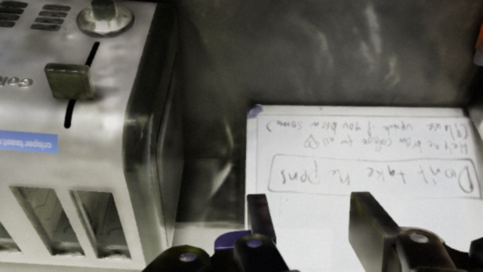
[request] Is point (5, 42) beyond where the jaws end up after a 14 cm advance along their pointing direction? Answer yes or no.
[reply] Yes
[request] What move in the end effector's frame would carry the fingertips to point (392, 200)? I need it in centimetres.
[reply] 15.4 cm right; 12.0 cm down; 28.8 cm forward
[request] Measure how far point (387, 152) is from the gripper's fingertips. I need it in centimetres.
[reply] About 36.6 cm
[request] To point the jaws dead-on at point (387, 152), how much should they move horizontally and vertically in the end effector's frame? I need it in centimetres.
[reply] 15.7 cm right; 7.3 cm down
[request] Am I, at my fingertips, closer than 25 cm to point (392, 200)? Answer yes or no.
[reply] No
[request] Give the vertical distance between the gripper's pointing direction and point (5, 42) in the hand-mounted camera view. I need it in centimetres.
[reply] 5.7 cm up
